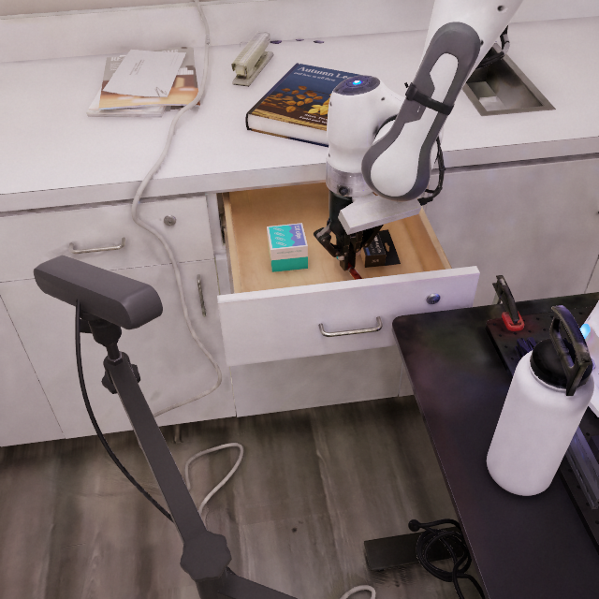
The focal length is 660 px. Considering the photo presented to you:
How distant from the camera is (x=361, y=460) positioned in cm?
178.9

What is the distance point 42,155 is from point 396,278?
0.738 m

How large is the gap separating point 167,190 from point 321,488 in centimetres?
90.4

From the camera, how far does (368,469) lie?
5.801ft

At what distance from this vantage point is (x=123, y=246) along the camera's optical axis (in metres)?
1.296

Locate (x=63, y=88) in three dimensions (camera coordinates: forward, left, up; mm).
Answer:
(1505, 539, 482)

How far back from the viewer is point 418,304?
44.81 inches

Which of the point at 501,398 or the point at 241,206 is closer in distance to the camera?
the point at 501,398

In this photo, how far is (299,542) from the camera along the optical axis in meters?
1.624

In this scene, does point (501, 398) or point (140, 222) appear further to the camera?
point (140, 222)

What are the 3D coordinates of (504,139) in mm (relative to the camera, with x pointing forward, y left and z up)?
(1312, -409, 317)

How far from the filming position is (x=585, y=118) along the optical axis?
136.9 cm

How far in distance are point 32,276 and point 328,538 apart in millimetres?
931

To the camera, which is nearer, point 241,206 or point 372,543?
point 241,206

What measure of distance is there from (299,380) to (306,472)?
0.859 feet

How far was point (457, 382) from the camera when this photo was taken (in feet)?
3.361

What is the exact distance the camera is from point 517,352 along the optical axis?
1.045 metres

